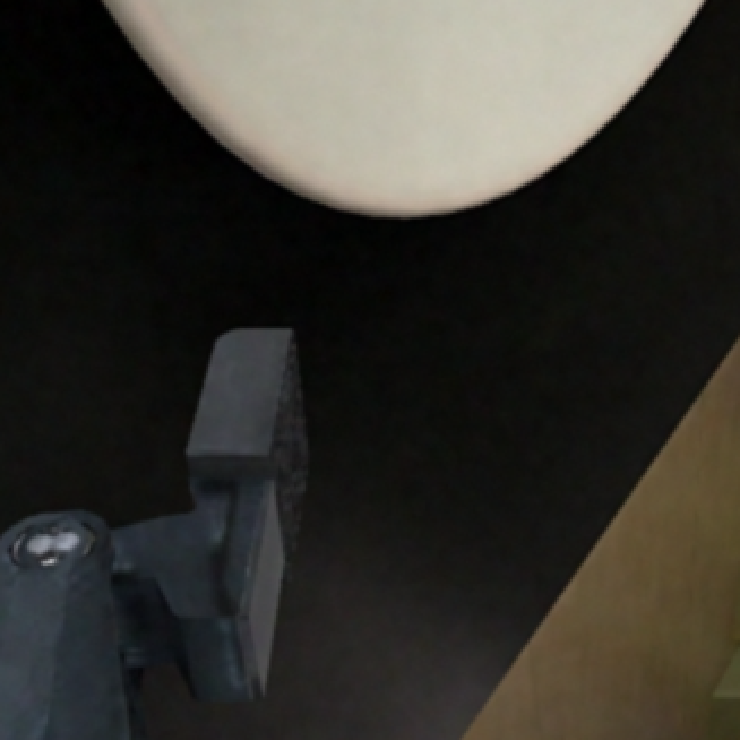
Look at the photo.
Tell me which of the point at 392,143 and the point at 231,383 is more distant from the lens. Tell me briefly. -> I think the point at 392,143.
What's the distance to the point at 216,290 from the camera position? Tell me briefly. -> I'd say 17.4 cm.
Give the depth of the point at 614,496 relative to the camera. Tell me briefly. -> 34.0 cm.
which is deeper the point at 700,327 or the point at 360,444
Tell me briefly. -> Looks like the point at 700,327.
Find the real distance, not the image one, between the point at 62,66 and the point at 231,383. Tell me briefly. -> About 3.9 cm apart.
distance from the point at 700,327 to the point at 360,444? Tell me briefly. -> My estimate is 15.6 cm.
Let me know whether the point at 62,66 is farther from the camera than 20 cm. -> No.
